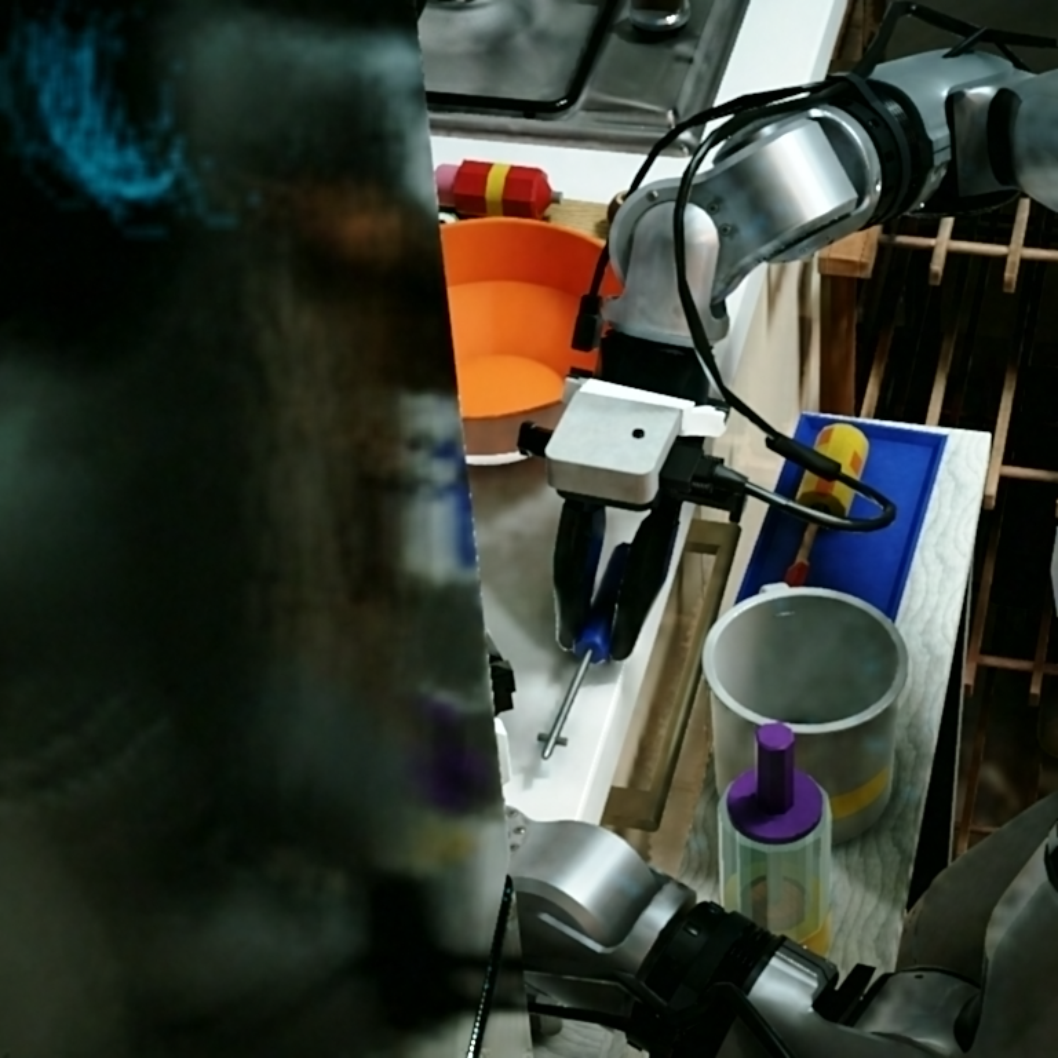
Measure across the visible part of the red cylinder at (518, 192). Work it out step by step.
Physical size: about 5.8 cm
Edge pixels: (454, 185), (563, 197)
Apparent size = sqrt((563 - 454)^2 + (197 - 185)^2) = 110 px
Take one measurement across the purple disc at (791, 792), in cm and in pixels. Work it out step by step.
Physical size: about 3.6 cm
Edge pixels: (746, 772), (822, 806)
Apparent size = sqrt((822 - 746)^2 + (806 - 772)^2) = 83 px
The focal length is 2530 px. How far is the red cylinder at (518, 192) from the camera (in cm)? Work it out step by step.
Depth = focal length * physical size / apparent size = 2530 * 5.8 / 110 = 133.4 cm
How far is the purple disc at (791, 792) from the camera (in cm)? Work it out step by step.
Depth = focal length * physical size / apparent size = 2530 * 3.6 / 83 = 109.7 cm
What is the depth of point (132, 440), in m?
0.45
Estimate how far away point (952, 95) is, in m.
1.12
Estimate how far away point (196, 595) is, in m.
0.49
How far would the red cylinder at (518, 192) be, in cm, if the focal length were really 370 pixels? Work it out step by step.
Depth = focal length * physical size / apparent size = 370 * 5.8 / 110 = 19.5 cm
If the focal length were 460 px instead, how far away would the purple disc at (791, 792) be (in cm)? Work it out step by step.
Depth = focal length * physical size / apparent size = 460 * 3.6 / 83 = 20.0 cm
